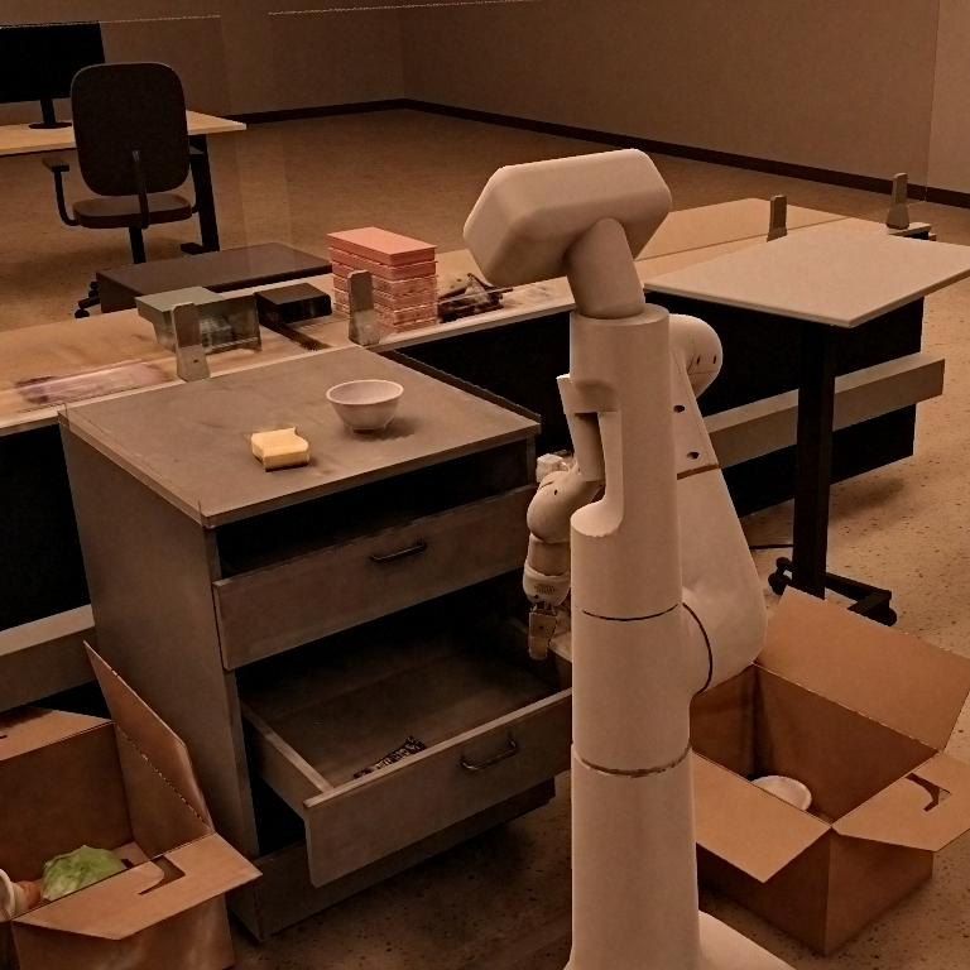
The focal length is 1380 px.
the white bowl near x=370, y=417 - width = 0.11m
